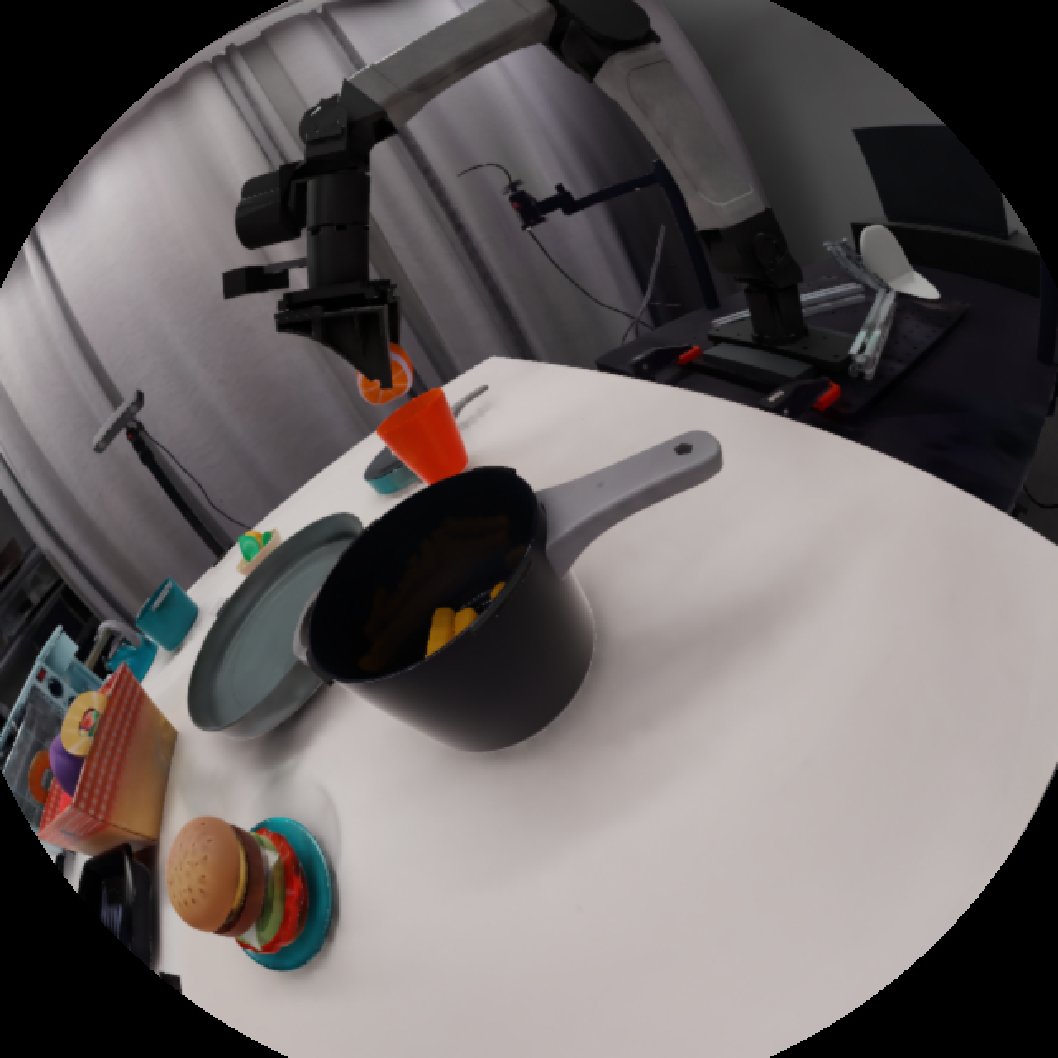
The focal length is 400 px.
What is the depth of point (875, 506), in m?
0.16
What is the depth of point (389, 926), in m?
0.11
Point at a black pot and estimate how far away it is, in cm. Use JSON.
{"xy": [519, 529], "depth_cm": 20.3}
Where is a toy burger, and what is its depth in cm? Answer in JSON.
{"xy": [271, 858], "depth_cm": 11.8}
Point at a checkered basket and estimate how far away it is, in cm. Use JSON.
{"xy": [141, 738], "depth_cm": 22.6}
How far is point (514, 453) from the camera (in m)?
0.38
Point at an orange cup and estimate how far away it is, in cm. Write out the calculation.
Location: (440, 438)
Edges: (395, 453), (457, 426)
Span in pixels = √((457 − 395)² + (453 − 426)²) = 68 px
Actual span ≈ 6.6 cm
Distance = focal length × actual span / span in pixels = 400 × 6.6 / 68 = 38.8 cm
